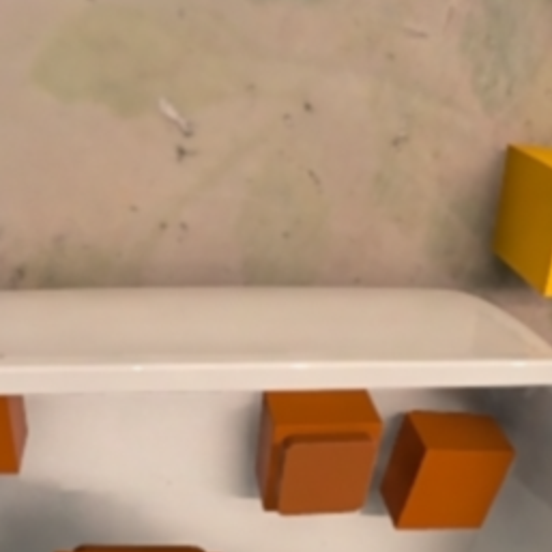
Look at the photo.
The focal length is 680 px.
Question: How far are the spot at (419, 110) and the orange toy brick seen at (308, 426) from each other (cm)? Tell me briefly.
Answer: About 8.9 cm apart.

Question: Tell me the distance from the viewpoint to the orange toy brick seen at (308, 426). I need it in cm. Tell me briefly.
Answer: It's 18.2 cm away.

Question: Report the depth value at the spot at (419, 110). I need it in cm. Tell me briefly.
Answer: Somewhere near 17.5 cm.

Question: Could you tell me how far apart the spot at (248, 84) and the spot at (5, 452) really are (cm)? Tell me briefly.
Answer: Roughly 11.3 cm.

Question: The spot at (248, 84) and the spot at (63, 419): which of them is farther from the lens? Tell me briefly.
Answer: The spot at (63, 419) is further away.

